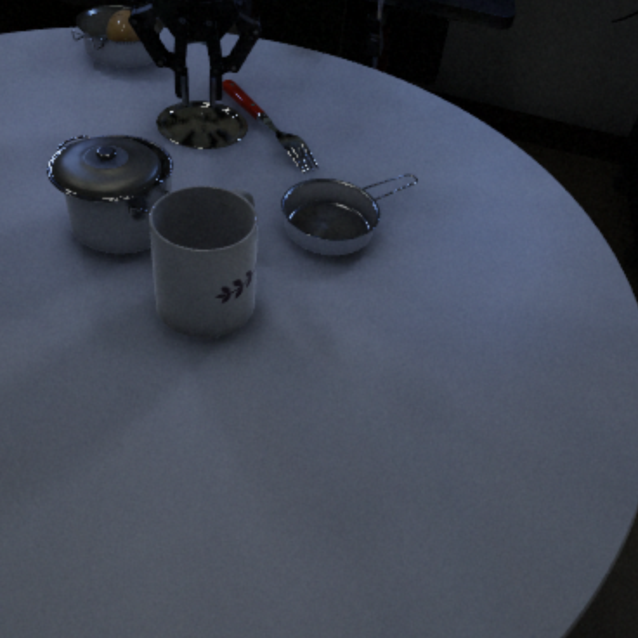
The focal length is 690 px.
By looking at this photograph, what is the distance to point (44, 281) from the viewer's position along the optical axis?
617 mm

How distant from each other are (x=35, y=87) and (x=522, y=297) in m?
0.599

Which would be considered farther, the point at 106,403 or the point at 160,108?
the point at 160,108

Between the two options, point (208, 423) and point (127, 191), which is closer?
point (208, 423)

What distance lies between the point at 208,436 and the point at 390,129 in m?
0.488

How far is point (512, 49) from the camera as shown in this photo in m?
2.085

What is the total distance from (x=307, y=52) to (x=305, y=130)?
20.4 cm

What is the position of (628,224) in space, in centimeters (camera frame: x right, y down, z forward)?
(96.3, -29.3, 201.9)

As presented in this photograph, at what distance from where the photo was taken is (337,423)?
54.2 centimetres

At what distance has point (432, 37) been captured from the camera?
153.2 centimetres

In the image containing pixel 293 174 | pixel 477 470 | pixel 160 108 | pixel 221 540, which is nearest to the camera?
pixel 221 540

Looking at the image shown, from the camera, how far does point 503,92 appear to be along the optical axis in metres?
2.193

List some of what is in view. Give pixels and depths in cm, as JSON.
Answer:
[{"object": "small steel pan", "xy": [328, 207], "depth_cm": 72.5}, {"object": "white mug", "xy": [188, 299], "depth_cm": 55.6}, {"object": "red handled fork", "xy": [259, 117], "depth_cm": 81.2}]

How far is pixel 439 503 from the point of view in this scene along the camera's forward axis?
501mm

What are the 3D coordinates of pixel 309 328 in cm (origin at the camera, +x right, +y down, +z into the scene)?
(-0.6, 0.8, 60.7)

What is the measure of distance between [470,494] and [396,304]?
198 mm

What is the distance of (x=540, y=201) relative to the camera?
2.542 ft

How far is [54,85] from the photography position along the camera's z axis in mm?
829
